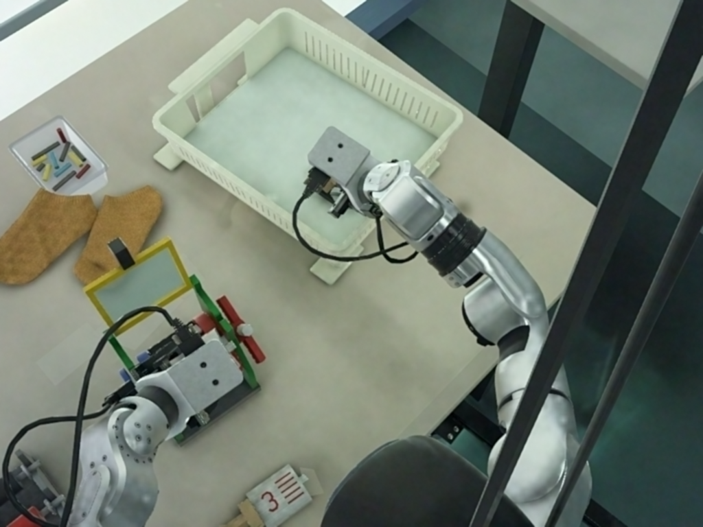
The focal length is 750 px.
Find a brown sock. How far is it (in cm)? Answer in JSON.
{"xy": [22, 265], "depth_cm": 100.5}
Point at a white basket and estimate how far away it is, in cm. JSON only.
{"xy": [243, 156], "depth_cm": 106.0}
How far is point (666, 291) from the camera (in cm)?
22.4
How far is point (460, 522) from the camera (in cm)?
40.9
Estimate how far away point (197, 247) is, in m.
1.040
